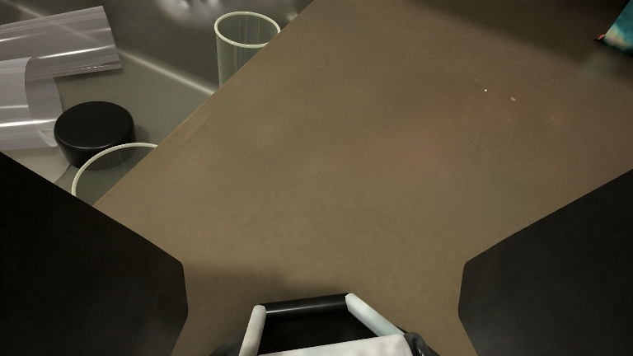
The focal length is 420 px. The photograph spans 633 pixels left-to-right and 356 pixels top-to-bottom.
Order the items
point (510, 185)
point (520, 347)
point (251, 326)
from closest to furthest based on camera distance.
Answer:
point (520, 347) → point (251, 326) → point (510, 185)

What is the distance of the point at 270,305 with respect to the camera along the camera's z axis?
0.391ft

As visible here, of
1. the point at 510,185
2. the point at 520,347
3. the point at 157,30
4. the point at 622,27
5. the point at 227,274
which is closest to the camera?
the point at 520,347

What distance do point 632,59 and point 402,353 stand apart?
0.316m

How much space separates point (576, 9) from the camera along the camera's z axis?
339mm

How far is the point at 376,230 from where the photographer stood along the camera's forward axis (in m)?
0.172

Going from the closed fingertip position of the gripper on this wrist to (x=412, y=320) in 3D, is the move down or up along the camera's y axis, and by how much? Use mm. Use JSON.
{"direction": "down", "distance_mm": 30}

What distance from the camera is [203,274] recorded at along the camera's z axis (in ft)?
0.488

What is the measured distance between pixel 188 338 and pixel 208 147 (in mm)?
83

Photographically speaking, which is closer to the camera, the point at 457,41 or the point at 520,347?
the point at 520,347

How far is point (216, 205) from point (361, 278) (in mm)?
64

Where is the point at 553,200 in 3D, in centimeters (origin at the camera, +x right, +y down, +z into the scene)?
(11.2, 1.1, 19.8)

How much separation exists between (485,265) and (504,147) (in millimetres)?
167

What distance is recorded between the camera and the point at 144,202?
16.4 centimetres

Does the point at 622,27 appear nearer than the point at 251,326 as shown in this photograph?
No

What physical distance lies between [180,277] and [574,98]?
10.40 inches

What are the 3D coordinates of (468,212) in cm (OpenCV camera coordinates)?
(6.7, 1.5, 18.6)

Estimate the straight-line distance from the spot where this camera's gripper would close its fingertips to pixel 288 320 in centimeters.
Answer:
4.7

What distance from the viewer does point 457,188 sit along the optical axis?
0.636 feet

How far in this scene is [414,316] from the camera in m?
0.151

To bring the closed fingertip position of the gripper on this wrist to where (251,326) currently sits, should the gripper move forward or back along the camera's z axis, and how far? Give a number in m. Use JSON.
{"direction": "forward", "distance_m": 0.029}

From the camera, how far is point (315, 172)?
187 mm

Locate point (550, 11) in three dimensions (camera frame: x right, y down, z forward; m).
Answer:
(0.183, -0.130, 0.328)

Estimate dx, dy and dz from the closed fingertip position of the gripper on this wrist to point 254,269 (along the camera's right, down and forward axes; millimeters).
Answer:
(-24, 13, 73)

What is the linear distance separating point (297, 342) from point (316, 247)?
54 millimetres

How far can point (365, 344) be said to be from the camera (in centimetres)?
9.5

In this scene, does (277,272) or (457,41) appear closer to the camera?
(277,272)
